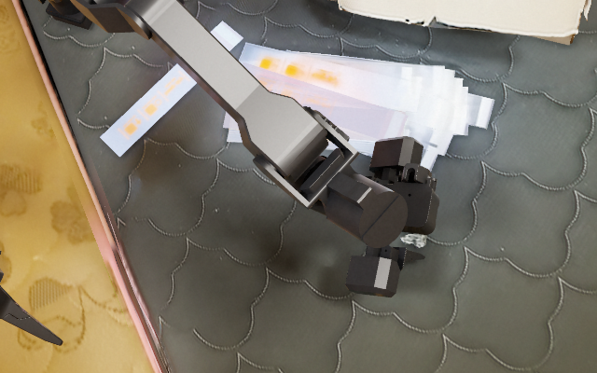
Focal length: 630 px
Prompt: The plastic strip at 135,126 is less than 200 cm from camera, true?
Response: yes

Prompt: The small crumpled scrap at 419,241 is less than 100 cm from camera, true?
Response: yes

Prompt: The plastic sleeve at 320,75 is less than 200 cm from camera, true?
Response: yes

